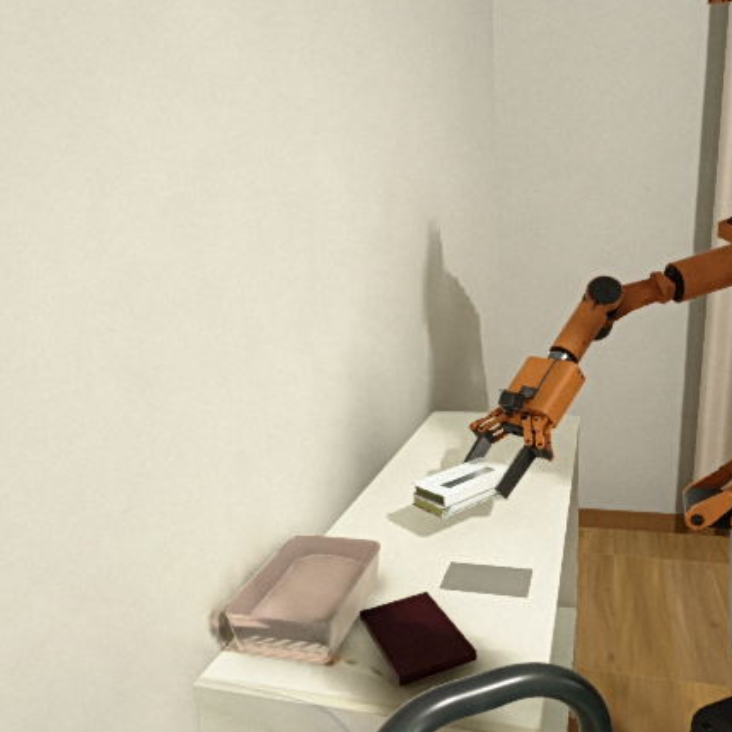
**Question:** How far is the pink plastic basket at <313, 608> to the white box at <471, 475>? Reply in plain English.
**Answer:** From the pink plastic basket at <313, 608> to the white box at <471, 475> it is 0.30 meters.

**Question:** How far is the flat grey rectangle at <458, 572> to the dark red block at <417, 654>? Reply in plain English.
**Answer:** From the flat grey rectangle at <458, 572> to the dark red block at <417, 654> it is 0.15 meters.

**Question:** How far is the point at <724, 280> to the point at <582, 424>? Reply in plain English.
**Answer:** From the point at <724, 280> to the point at <582, 424> it is 1.23 meters.

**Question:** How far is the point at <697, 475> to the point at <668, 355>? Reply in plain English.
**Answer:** From the point at <697, 475> to the point at <668, 355> it is 0.39 meters.

